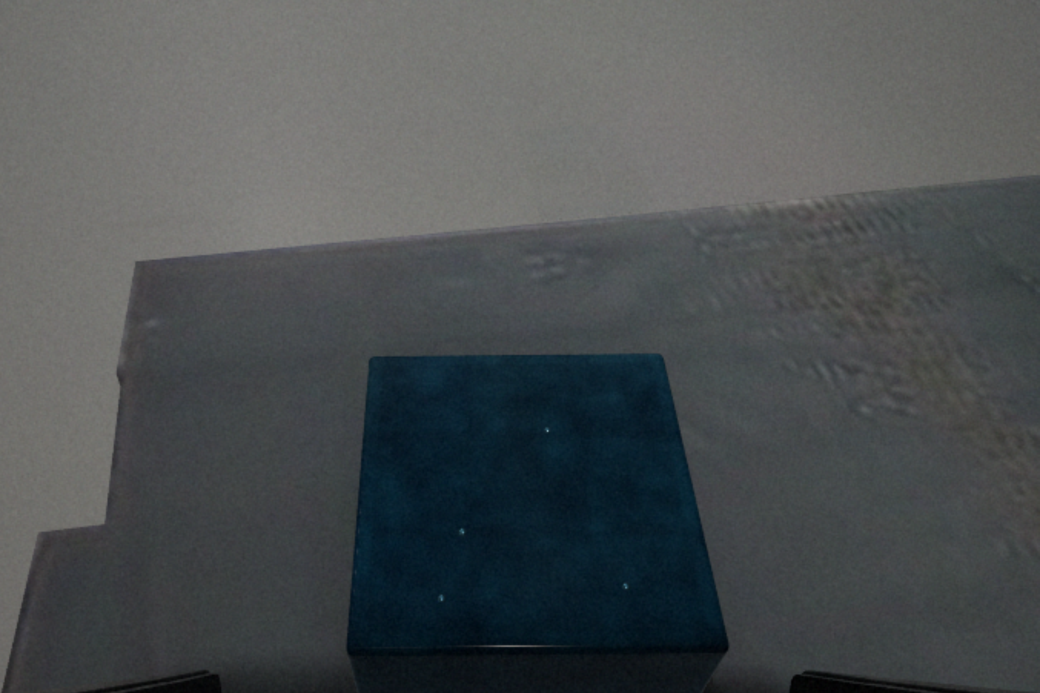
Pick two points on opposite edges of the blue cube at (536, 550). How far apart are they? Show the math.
Real span ≈ 5.8 cm
Endpoints: (353, 550), (707, 550)
Span in the image = 707 − 353 = 354 px
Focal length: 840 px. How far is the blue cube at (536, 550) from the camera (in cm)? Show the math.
Depth = focal length × real span / span in the image = 840 × 5.8 / 354 = 13.8 cm
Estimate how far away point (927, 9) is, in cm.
37.4
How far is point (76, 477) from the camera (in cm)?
21.5
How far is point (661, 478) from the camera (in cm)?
14.6
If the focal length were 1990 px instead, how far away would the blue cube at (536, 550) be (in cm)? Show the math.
Depth = focal length × real span / span in the image = 1990 × 5.8 / 354 = 32.6 cm
